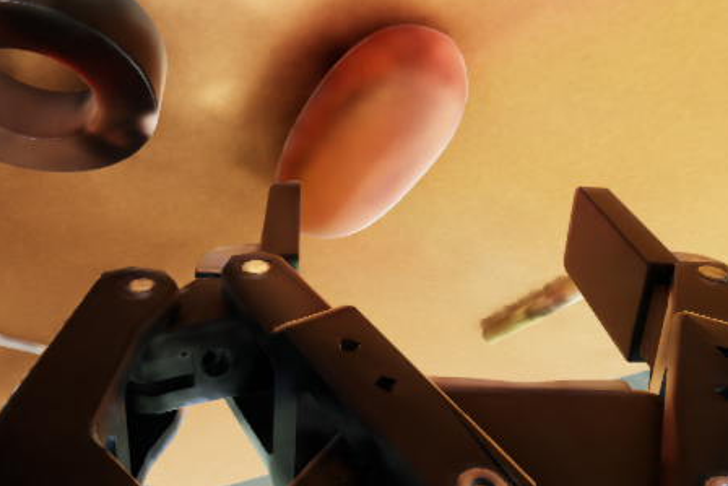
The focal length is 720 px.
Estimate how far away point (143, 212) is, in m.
0.261
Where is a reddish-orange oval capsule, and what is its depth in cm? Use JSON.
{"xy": [402, 101], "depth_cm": 18.0}
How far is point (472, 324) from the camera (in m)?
0.330
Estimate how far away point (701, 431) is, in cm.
8.2
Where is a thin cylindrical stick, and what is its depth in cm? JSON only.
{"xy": [512, 322], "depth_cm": 31.4}
